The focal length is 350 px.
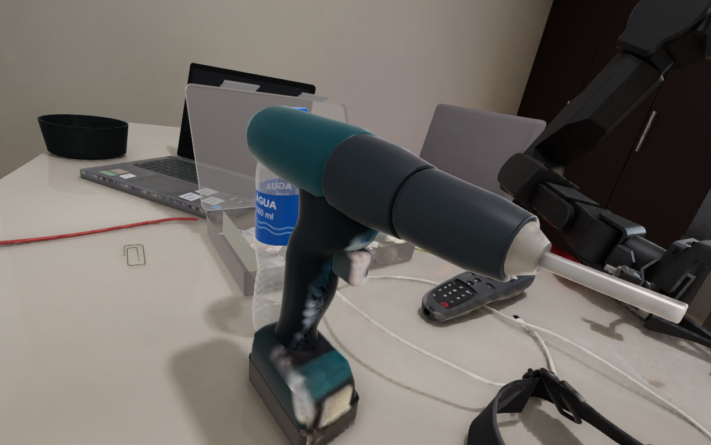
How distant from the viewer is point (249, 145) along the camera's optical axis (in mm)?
226

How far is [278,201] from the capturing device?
0.932 feet

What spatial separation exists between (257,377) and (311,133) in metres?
0.19

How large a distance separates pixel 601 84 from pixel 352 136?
0.73 m

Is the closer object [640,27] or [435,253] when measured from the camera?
[435,253]

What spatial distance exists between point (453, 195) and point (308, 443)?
0.19 meters

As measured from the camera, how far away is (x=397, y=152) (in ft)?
0.53

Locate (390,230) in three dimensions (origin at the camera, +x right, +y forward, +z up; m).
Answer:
(0.016, 0.157, -0.004)

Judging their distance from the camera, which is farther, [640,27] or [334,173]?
[640,27]

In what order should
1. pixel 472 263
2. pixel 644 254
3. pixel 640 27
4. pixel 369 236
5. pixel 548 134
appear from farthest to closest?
1. pixel 548 134
2. pixel 640 27
3. pixel 644 254
4. pixel 369 236
5. pixel 472 263

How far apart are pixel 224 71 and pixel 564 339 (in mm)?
795

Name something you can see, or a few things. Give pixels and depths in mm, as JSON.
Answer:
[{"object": "white cable", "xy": [528, 330], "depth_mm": 411}, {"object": "black strap", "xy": [566, 394], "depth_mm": 265}, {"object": "teal cordless drill", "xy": [349, 204], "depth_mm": 164}, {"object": "red cable", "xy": [170, 219], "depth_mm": 522}, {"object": "black bowl", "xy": [110, 141], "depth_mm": 742}]

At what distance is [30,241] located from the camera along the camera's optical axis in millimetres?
414

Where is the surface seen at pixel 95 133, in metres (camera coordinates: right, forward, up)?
(-0.533, 0.713, 0.182)

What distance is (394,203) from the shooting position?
0.489 feet

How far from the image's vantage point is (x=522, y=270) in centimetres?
12.4

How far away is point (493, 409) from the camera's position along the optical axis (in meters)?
0.24

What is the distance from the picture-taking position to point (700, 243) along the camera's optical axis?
40.1cm
